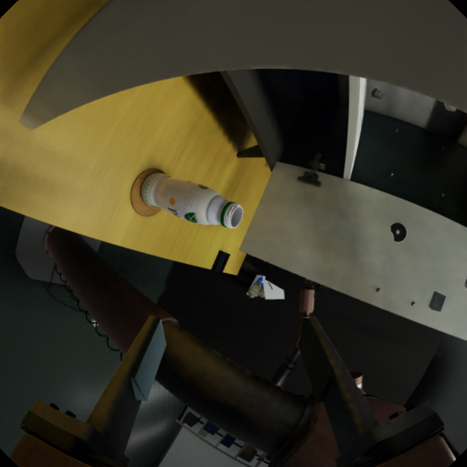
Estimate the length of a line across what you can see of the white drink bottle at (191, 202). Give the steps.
Physical size ≈ 6.3 cm
Endpoints: (186, 220), (198, 183)
Size in pixels = √((198 - 186)² + (220 - 183)²) = 39 px
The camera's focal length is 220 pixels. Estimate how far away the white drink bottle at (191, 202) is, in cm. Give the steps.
Distance from the camera = focal length × physical size / size in pixels = 220 × 6.3 / 39 = 35.5 cm
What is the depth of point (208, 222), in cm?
34.1
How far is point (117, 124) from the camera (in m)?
0.299
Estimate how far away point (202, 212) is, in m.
0.326
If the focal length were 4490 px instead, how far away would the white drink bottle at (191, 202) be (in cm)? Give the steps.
Distance from the camera = focal length × physical size / size in pixels = 4490 × 6.3 / 39 = 725.3 cm
